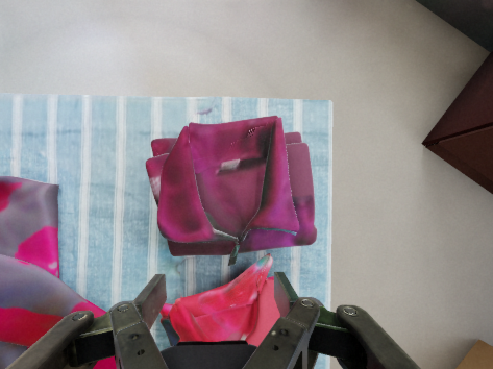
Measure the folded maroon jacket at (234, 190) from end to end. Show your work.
True size ≈ 23.4 cm
Edges: (155, 200), (312, 181)
Apparent size = √((312 - 155)² + (200 - 181)²) = 158 px
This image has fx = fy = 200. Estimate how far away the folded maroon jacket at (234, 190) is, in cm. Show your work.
Depth = focal length · true size / apparent size = 200 · 23.4 / 158 = 29.6 cm
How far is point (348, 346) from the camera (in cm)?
9.0
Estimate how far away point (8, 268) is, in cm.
37.2
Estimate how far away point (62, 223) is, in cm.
42.1
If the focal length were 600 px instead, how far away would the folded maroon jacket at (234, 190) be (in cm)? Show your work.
Depth = focal length · true size / apparent size = 600 · 23.4 / 158 = 88.9 cm
